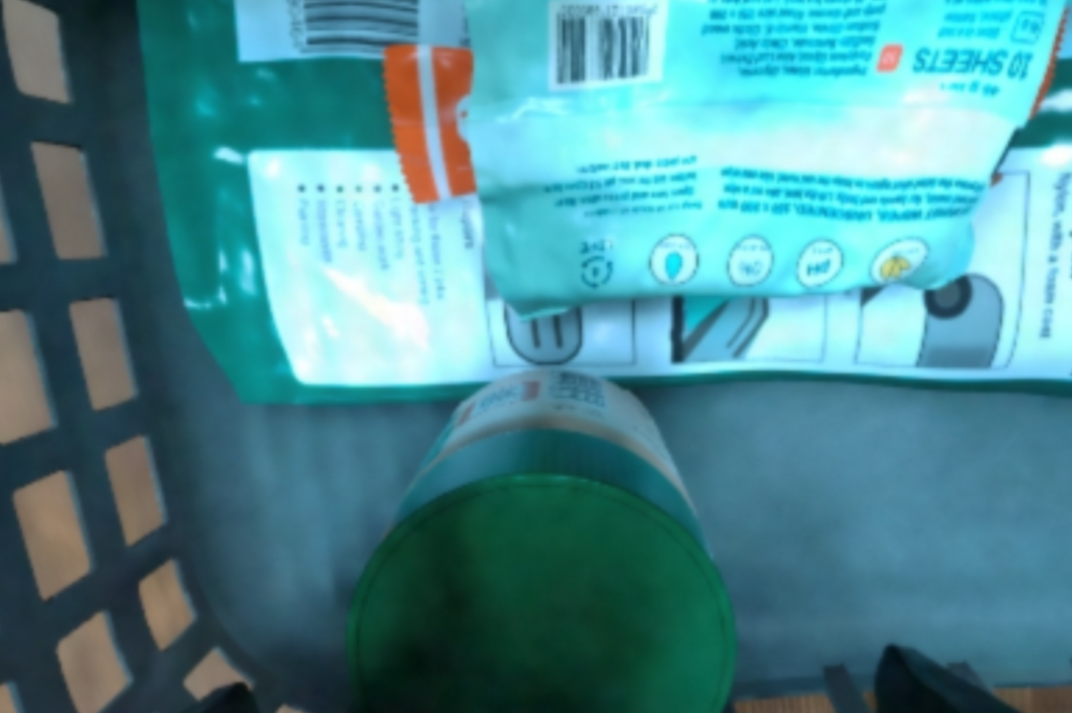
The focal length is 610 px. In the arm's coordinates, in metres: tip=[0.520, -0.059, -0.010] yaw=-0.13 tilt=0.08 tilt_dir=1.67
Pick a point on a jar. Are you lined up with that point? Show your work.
Jar: pixel (600, 416)
Where the gripper would land: (564, 663)
Gap right in the picture ≈ 0.008 m
Gap up in the picture ≈ 0.031 m
Picture right, in the arm's axes = (cos(yaw), sin(yaw)) = (cos(-0.13), sin(-0.13)) = (0.992, -0.130)
Picture up, in the arm's axes = (-sin(yaw), cos(yaw)) = (0.130, 0.992)
Move = gap right × picture right + gap up × picture up = 0.008 × (0.992, -0.130) + 0.031 × (0.130, 0.992) = (0.012, 0.030) m
New position = tip + move = (0.520, -0.059) + (0.012, 0.030) = (0.532, -0.029) m
Length of the move = √(0.012² + 0.030²) = 0.032 m
Lined up (within 0.02 m)? 0.032 ≥ 0.02, so no
